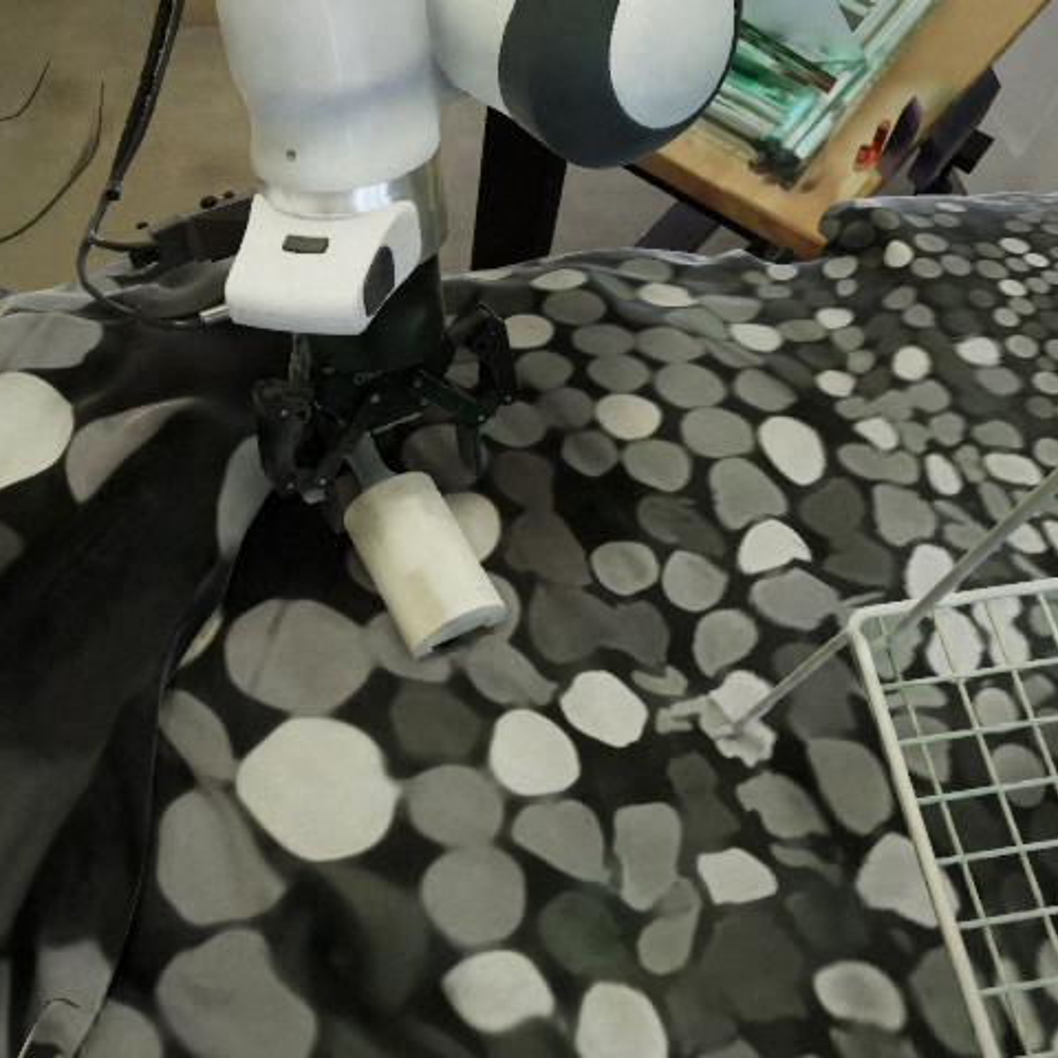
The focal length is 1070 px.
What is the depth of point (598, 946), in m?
0.576
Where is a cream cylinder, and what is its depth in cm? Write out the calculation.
Pixel: (413, 549)
Opposite edges: (364, 564), (453, 516)
Apparent span = sqrt((453 - 364)**2 + (564 - 516)**2) = 101 px
True span ~ 6.1 cm
Depth = focal length * true span / apparent span = 1070 * 6.1 / 101 = 64.6 cm
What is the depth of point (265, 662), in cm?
62.8
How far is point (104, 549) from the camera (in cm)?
59.2
